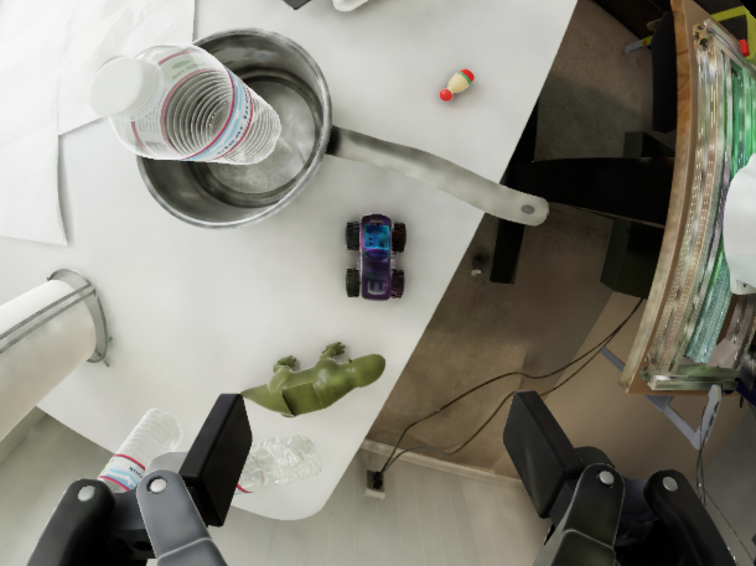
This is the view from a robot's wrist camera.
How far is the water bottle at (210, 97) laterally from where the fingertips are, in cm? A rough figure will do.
7 centimeters left
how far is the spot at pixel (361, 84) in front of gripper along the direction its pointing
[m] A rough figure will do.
0.22 meters
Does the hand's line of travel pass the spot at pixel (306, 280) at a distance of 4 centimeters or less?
no
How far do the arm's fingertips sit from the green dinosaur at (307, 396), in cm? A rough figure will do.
22 centimeters
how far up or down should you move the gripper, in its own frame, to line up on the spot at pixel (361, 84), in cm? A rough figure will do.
16 centimeters up
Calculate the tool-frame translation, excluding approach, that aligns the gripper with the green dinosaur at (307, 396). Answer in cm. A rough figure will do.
6 centimeters left, then 12 centimeters down
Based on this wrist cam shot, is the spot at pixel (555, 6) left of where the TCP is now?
no
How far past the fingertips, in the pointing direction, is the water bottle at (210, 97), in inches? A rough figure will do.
2 inches
